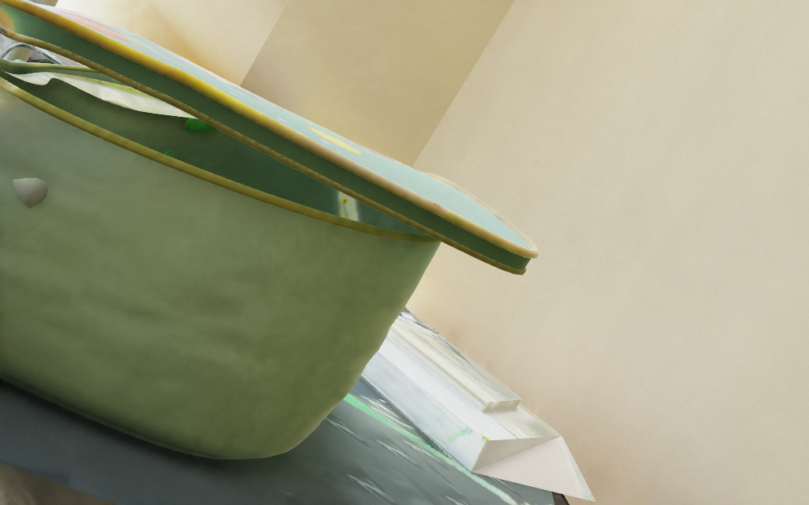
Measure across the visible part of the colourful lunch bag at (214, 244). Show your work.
Physical size ~ 14.2 cm
Edges: (126, 433), (279, 106)
Apparent size = sqrt((279 - 126)**2 + (433 - 106)**2) = 361 px
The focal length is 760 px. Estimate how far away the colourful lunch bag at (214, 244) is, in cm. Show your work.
Depth = focal length * physical size / apparent size = 760 * 14.2 / 361 = 29.9 cm
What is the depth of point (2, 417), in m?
0.274
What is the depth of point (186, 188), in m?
0.275
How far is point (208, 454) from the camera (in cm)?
31.9
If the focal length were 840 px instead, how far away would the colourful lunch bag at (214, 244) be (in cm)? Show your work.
Depth = focal length * physical size / apparent size = 840 * 14.2 / 361 = 33.0 cm
